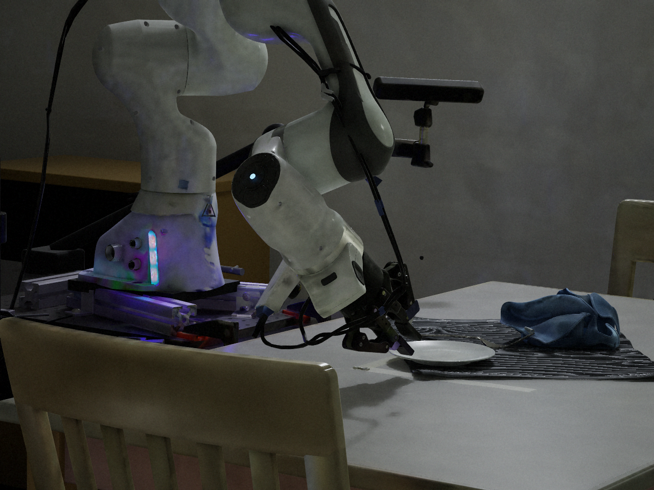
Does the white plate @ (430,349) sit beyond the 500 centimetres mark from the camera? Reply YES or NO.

NO

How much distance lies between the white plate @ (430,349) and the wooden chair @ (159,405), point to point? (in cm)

73 centimetres

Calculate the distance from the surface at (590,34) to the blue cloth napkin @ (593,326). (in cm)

150 centimetres

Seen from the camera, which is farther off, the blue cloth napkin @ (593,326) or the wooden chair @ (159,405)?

the blue cloth napkin

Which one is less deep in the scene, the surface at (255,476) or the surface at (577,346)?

the surface at (255,476)

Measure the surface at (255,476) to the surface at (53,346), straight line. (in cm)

26 centimetres

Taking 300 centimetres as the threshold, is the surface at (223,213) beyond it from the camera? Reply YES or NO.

YES

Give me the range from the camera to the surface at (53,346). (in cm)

214 centimetres

